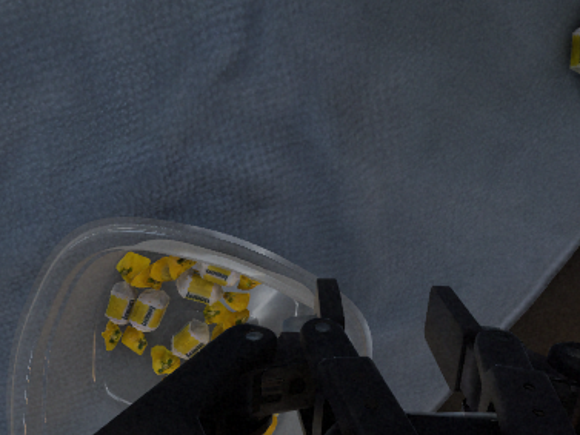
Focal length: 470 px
measured depth of the wrapped candy at (120, 294): 26.2 cm
spatial distance the wrapped candy at (120, 294) to the sweet at (156, 309): 2.1 cm
point (505, 308) range from camera: 27.2 cm
range to the sweet at (156, 309): 26.4 cm
point (148, 100) depth from viewpoint: 24.3 cm
point (303, 328) distance from viewpoint: 12.3 cm
front-most of point (476, 294), point (446, 8): Point (446, 8)
est. distance point (374, 194) to point (476, 294): 8.9 cm
